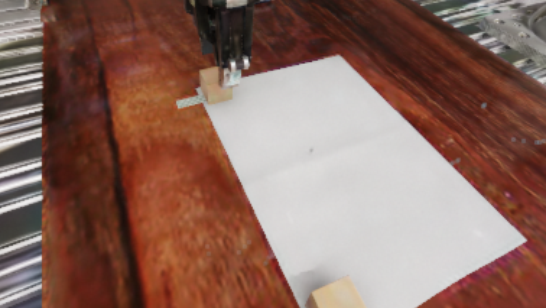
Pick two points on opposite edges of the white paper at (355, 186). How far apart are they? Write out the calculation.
Physical size ≈ 28.8 cm
Edges: (283, 68), (425, 300)
Apparent size = √((425 − 283)² + (300 − 68)²) = 272 px
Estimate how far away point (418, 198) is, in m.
0.311
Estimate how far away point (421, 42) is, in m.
0.510
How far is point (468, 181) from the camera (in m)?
0.329
